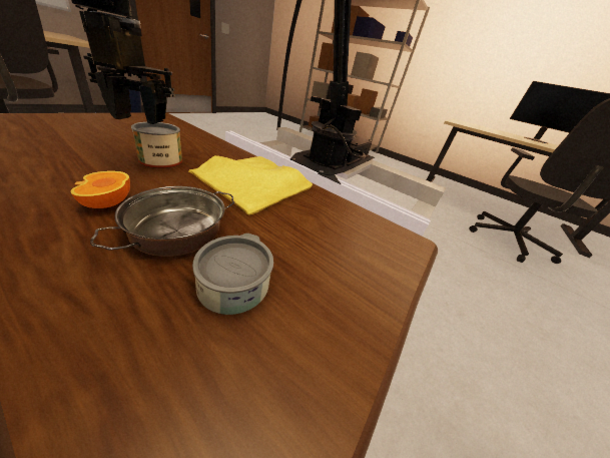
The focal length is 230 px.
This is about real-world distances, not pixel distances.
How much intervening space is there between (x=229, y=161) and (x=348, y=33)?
29.5 centimetres

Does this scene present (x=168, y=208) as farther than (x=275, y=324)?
Yes

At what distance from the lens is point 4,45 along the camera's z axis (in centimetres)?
115.9

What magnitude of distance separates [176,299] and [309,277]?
11.9cm

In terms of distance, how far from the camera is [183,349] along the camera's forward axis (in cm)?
16.8

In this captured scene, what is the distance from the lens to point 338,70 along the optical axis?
38.9 centimetres

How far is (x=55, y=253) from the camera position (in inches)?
8.18

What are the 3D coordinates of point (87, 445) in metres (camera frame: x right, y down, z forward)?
(-0.108, 0.106, 0.127)

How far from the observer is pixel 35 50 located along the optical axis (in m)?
1.254

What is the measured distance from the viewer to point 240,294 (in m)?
0.181

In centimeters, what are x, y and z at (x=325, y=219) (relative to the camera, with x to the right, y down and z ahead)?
(3.1, -1.8, 33.2)

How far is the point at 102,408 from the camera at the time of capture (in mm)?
138

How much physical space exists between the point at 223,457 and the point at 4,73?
2.131 meters

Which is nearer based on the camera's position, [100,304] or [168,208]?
[100,304]

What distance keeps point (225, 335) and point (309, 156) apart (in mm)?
410

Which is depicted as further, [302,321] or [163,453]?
[302,321]

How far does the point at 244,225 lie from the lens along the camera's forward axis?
28.7 centimetres
